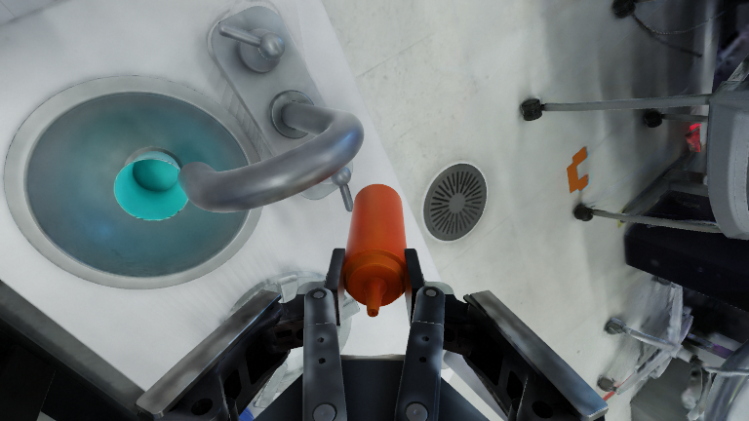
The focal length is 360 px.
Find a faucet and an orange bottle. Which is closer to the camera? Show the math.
Faucet: at (333, 147), depth ≈ 16.6 cm
Orange bottle: at (371, 231), depth ≈ 19.4 cm
Depths: 16.6 < 19.4
Closer: faucet
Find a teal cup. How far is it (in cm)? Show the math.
Pixel: (135, 193)
Endpoints: (140, 155), (157, 221)
Span in pixels = √((157 - 140)² + (221 - 155)²) = 68 px
True span ≈ 5.2 cm
Depth = focal length · true span / span in pixels = 360 · 5.2 / 68 = 27.5 cm
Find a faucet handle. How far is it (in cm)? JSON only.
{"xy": [260, 44], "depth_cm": 22.8}
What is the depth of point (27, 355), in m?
0.569
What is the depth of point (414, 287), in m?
0.161
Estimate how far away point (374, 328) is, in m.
0.428
